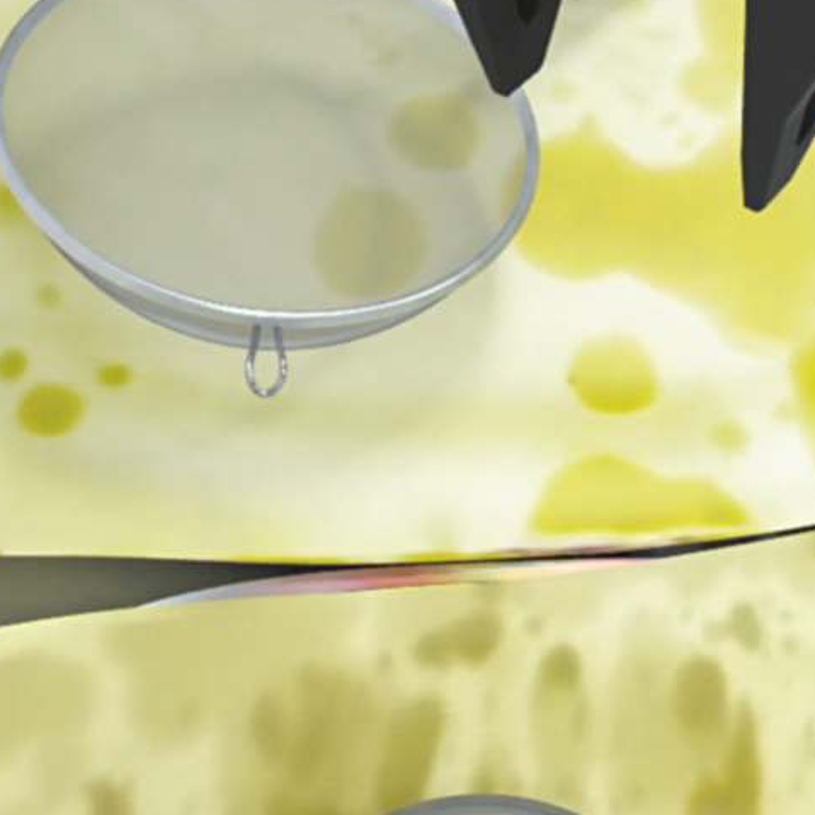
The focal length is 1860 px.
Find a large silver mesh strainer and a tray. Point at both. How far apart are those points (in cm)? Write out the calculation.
Large silver mesh strainer: pixel (247, 70), depth ≈ 75.2 cm
Tray: pixel (279, 586), depth ≈ 65.2 cm
Offset in the image plane ≈ 19.5 cm
Depth offset = 75.2 - 65.2 = 10.0 cm
Total distance = √(offset in the image plane² + depth offset²) = √(19.5² + 10.0²) = 21.9 cm
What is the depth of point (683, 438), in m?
0.70
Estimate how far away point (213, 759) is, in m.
0.62
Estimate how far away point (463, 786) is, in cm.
63.5
